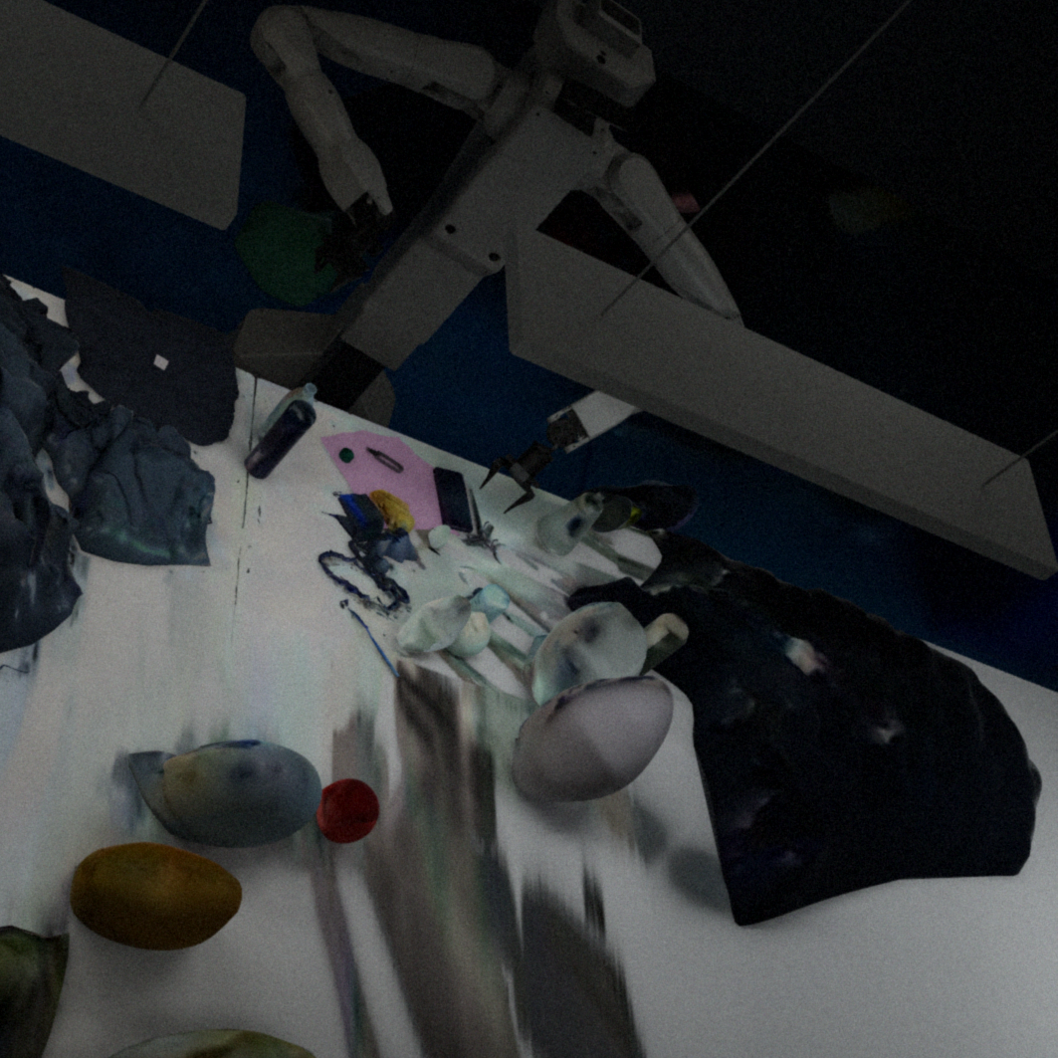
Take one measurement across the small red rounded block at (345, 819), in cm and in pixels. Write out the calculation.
True size ~ 12.8 cm
Endpoints: (339, 842), (357, 779)
Size in pixels = sqrt((357 - 339)**2 + (842 - 779)**2) = 66 px
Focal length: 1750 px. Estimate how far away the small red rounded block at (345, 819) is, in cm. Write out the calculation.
Distance from the camera = focal length * true size / size in pixels = 1750 * 12.8 / 66 = 339.4 cm
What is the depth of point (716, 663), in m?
4.240
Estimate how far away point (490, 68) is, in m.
3.778
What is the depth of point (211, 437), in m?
3.847
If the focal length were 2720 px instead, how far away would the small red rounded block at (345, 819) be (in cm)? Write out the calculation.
Distance from the camera = focal length * true size / size in pixels = 2720 * 12.8 / 66 = 527.5 cm
